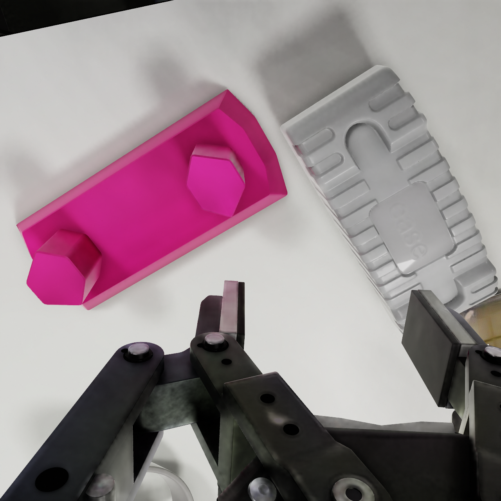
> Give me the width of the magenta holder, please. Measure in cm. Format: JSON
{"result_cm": 6.5}
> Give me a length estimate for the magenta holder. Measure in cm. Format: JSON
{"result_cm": 13.8}
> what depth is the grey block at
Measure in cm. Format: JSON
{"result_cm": 21.2}
